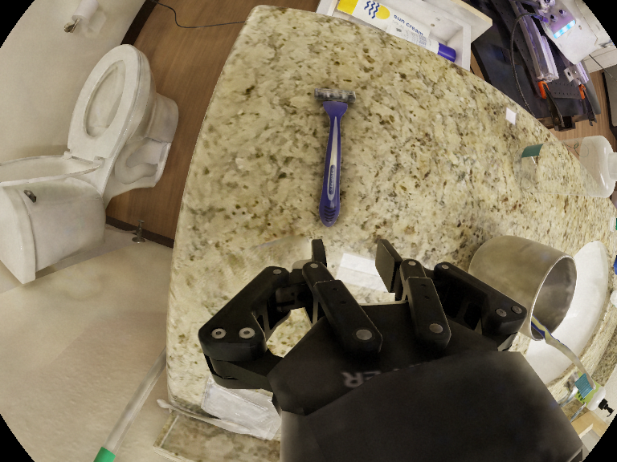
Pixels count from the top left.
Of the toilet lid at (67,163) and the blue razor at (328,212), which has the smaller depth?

The blue razor.

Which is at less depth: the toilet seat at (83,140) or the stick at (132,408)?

The stick.

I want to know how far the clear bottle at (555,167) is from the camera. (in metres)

Approx. 0.15m.

